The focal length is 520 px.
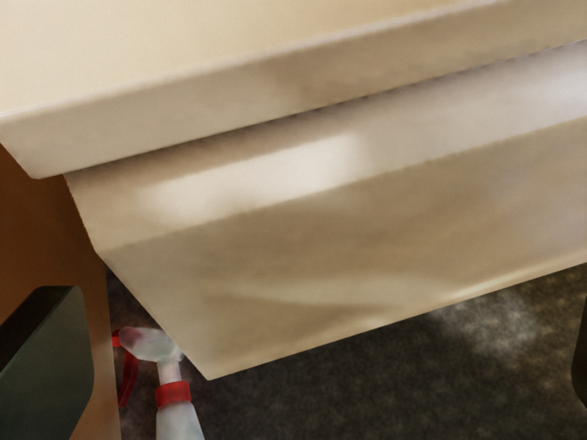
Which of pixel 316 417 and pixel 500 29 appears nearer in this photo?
pixel 500 29

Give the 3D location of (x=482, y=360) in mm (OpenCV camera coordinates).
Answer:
(198, 147, 546)

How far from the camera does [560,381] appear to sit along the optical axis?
1.757 feet

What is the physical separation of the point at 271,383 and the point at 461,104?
0.491 meters

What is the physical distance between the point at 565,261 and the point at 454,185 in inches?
4.30

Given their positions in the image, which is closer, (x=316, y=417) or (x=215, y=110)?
(x=215, y=110)

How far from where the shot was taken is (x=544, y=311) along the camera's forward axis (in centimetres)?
56.9

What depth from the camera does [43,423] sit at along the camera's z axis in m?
0.074

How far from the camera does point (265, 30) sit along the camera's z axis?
5.9 cm

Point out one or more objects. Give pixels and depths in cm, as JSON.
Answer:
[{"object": "spray bottle", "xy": [181, 412], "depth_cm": 47.4}]

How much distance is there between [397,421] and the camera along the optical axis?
0.520 meters

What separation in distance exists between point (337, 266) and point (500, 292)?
20.16 inches

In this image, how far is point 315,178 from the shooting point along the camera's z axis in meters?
0.087

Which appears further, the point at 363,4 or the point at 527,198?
the point at 527,198

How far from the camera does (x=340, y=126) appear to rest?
85 mm

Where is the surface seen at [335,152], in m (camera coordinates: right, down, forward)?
(0.007, -0.011, 0.087)

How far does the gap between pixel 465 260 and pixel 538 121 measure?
6.4 cm

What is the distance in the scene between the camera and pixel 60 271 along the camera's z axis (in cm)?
36.8
